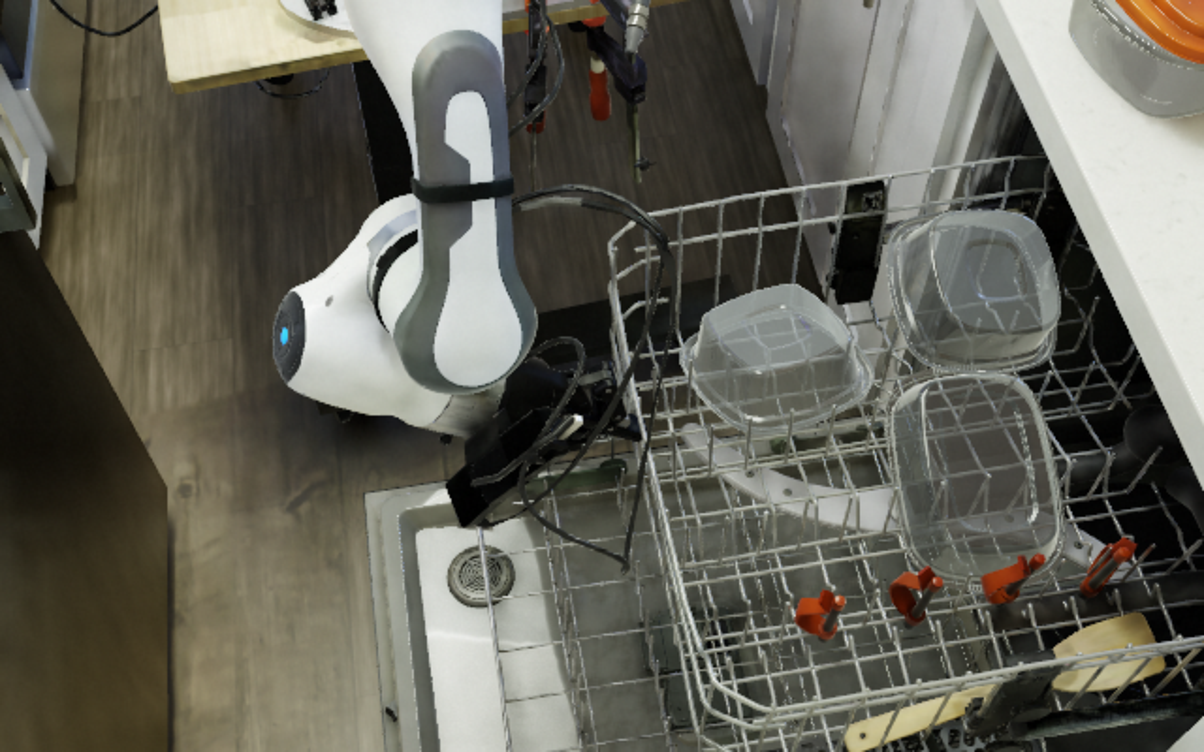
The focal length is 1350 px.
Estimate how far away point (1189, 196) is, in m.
1.027
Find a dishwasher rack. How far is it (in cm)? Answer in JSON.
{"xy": [1099, 593], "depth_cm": 126.6}
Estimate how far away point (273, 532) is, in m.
1.905
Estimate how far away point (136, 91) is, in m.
2.386
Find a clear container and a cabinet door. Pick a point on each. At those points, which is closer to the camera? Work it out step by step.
Clear container: pixel (800, 337), depth ≈ 132.9 cm
Cabinet door: pixel (757, 42), depth ≈ 216.6 cm
Depths: 132.9 < 216.6
Answer: clear container
